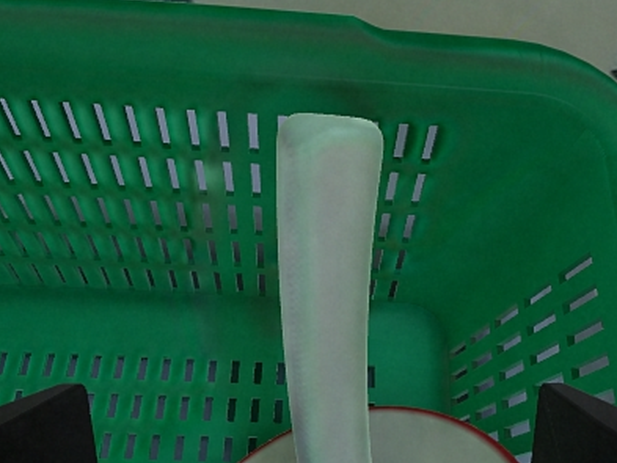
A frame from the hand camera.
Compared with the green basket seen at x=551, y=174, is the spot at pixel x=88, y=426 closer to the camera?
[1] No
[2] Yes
2
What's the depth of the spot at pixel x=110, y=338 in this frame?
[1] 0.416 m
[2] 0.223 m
2
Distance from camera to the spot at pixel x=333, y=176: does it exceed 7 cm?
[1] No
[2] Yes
2
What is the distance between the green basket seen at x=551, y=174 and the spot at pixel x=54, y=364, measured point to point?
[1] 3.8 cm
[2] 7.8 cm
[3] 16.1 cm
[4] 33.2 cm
3
